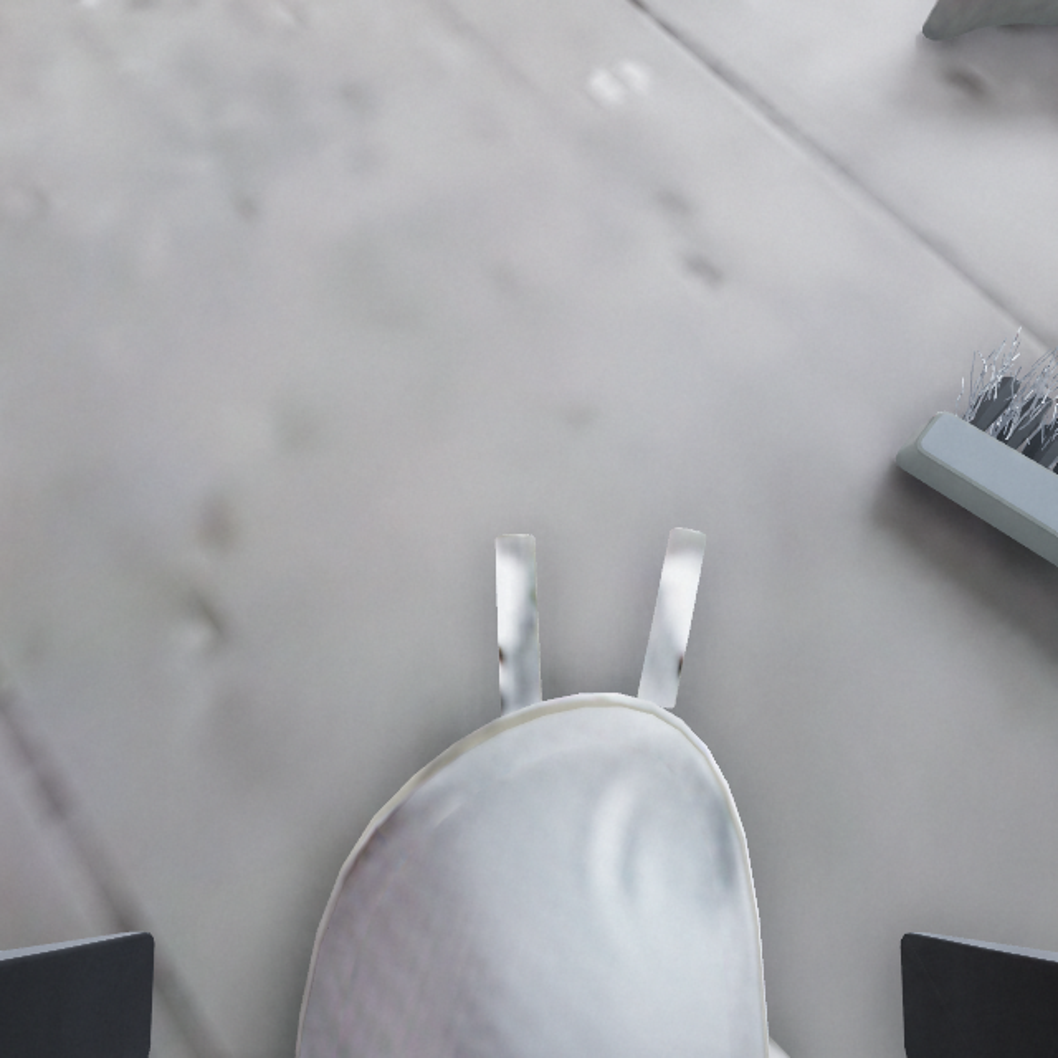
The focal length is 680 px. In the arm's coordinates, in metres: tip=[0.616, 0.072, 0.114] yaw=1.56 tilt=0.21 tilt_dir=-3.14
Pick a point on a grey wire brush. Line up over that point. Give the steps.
Grey wire brush: pixel (941, 445)
Going straight down, the gripper lands at: (528, 936)
Error right in the image: about 0.065 m
Error up in the image: about 0.073 m
Image right, in the arm's axes = (cos(yaw), sin(yaw)) = (cos(1.56), sin(1.56)) = (0.011, 1.000)
Image up, in the arm's axes = (-sin(yaw), cos(yaw)) = (-1.000, 0.011)
Move = error right * image right + error up * image up = 0.065 * (0.011, 1.000) + 0.073 * (-1.000, 0.011) = (-0.072, 0.066) m
Goal = tip + move = (0.616, 0.072) + (-0.072, 0.066) = (0.544, 0.138) m
Distance to move = sqrt((-0.072)^2 + 0.066^2) = 0.098 m
Lined up to begin with (within 0.02 m)? 0.098 >= 0.02, so no
